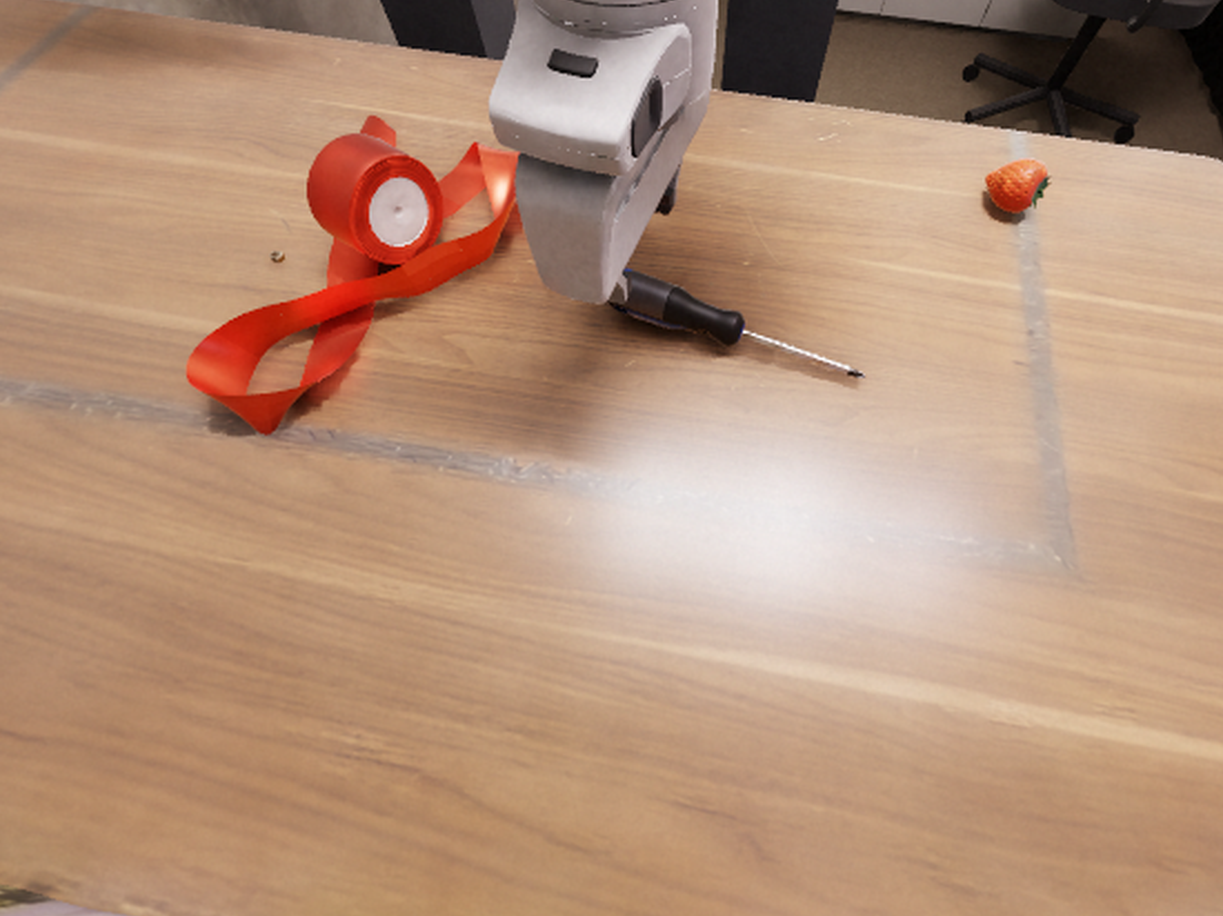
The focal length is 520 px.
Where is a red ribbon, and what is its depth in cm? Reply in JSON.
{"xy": [343, 178], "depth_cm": 37.4}
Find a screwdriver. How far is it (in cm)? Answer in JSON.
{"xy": [645, 301], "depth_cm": 40.0}
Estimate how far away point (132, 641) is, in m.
0.32
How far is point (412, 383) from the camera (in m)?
0.40
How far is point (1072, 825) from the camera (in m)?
0.29
